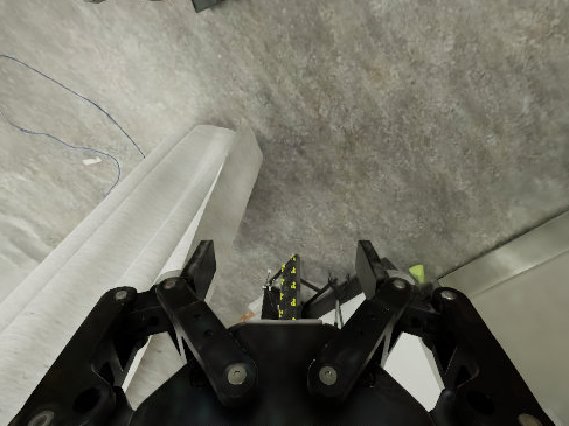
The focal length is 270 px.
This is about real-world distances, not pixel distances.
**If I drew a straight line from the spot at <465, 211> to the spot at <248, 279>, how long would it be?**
1.40 m

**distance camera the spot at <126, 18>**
1.12 m

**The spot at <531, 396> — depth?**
0.07 m

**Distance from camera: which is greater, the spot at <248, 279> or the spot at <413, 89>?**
the spot at <248, 279>

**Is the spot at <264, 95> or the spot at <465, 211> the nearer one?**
the spot at <264, 95>

